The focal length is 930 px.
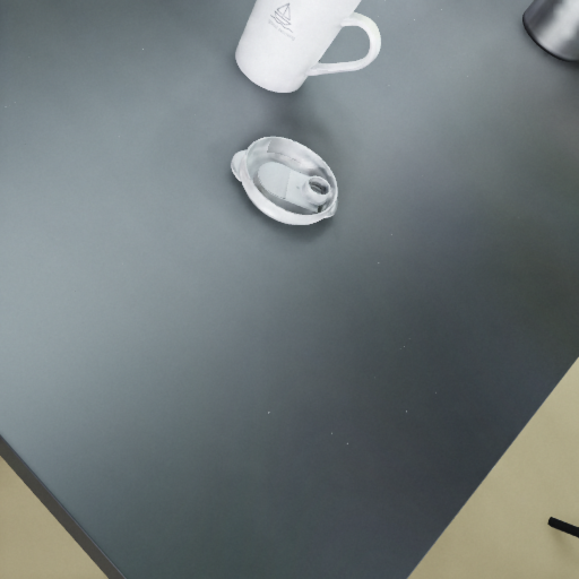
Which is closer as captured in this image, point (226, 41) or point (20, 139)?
point (20, 139)

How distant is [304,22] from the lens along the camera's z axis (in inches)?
31.50

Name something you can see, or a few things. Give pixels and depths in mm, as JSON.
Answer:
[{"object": "white mug", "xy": [288, 28], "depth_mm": 809}, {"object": "cup lid", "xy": [278, 172], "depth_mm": 793}]

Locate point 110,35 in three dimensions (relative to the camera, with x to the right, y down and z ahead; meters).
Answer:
(-0.157, -0.222, 0.817)

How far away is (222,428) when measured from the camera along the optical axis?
63.7 cm

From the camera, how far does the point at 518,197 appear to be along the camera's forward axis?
940mm

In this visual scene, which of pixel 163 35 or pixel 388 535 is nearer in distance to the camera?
pixel 388 535

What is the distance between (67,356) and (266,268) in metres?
0.187

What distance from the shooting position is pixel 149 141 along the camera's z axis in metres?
0.763

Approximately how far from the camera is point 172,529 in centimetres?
57.9

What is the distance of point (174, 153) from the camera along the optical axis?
0.768 m

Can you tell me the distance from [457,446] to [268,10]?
1.320 ft

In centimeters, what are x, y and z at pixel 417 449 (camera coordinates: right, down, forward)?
(9.6, 12.0, 69.9)

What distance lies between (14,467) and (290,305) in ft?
0.812

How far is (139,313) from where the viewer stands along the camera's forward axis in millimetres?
662

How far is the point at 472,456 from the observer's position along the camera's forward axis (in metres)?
0.718

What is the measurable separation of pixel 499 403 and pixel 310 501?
21.0cm

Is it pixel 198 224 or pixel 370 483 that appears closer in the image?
pixel 370 483
